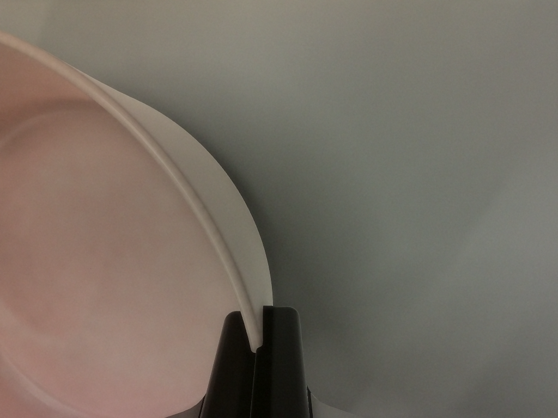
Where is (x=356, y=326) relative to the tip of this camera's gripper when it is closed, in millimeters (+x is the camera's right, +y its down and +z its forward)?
(24, 4, 39)

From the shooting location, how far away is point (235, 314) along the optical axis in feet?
0.251

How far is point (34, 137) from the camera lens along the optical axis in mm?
116

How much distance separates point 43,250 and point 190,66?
0.210ft

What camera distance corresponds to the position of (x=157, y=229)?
0.113m

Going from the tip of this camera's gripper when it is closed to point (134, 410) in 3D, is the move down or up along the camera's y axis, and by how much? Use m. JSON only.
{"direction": "down", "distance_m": 0.029}

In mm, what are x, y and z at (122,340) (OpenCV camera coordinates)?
(-43, 36, 124)

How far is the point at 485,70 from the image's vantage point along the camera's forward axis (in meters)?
0.100

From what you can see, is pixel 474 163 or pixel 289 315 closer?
pixel 289 315

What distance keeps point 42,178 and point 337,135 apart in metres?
0.077

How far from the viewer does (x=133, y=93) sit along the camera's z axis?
4.72 inches

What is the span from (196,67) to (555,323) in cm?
10.8

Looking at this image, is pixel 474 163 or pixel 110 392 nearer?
pixel 474 163

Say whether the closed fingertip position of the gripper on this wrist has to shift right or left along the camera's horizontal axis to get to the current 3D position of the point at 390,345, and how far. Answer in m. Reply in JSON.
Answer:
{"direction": "right", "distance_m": 0.033}

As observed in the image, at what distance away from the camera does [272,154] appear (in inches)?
4.54

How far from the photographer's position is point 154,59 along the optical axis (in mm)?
116

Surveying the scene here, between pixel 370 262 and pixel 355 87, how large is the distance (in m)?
0.044

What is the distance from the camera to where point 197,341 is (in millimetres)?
118

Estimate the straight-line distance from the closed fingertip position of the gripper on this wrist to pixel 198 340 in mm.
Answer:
40

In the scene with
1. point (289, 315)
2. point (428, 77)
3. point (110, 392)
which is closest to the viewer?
point (289, 315)

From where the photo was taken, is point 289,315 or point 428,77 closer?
point 289,315

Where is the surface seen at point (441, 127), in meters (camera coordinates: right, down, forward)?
(0.038, -0.019, 0.105)

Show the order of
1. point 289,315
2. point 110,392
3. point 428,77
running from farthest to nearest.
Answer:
1. point 110,392
2. point 428,77
3. point 289,315

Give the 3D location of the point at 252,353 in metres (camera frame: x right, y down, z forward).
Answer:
(-0.004, 0.021, 0.064)

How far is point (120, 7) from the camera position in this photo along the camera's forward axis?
0.378 feet

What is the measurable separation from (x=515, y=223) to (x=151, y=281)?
0.090 meters

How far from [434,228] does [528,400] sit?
5.1 cm
